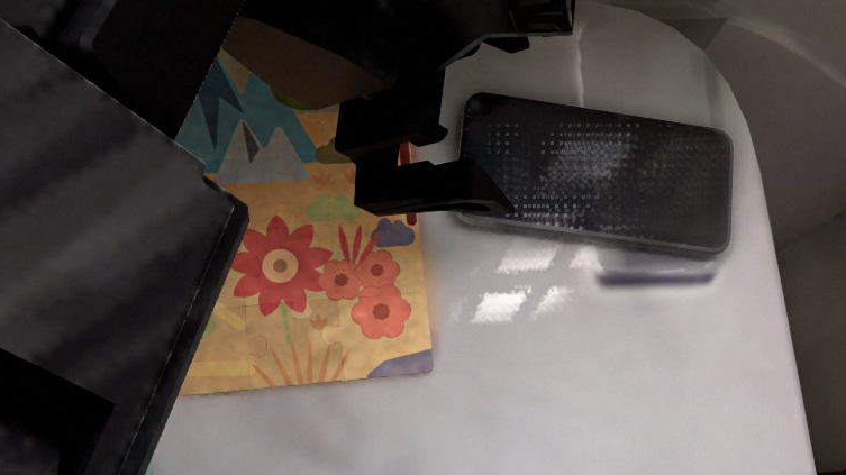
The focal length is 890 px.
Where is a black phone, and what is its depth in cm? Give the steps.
Location: (640, 186)
Opposite edges: (458, 155), (732, 193)
Size in the image = sqrt((732 - 458)**2 + (193 - 155)**2) = 277 px
True size ~ 17.3 cm
Distance = focal length * true size / size in the image = 890 * 17.3 / 277 = 55.6 cm
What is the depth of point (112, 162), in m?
0.23
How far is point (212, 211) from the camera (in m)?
0.25
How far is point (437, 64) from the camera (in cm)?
41.3
